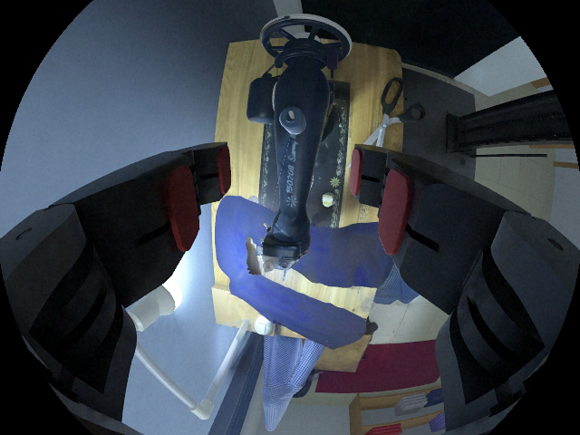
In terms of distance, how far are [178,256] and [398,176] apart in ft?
0.306

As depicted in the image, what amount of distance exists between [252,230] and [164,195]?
38.9cm

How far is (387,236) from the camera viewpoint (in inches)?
3.14

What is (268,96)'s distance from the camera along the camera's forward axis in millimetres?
297

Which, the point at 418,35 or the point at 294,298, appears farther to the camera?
the point at 418,35

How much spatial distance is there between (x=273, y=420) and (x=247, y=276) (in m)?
0.685

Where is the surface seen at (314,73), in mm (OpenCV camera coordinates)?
(33, -190, 219)

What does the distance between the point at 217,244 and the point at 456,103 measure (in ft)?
3.683

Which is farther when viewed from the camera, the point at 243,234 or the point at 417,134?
the point at 417,134

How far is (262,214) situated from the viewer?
448 millimetres

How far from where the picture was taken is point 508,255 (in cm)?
2.2

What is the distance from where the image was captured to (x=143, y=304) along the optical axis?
0.209 m

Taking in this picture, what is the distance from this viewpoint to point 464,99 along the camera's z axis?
1.921 ft

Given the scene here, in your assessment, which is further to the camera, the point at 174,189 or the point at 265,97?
the point at 265,97

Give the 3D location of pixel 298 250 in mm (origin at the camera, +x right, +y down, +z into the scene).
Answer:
(11, 43, 257)

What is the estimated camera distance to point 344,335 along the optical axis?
0.491 meters

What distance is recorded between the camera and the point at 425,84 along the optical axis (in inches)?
24.08
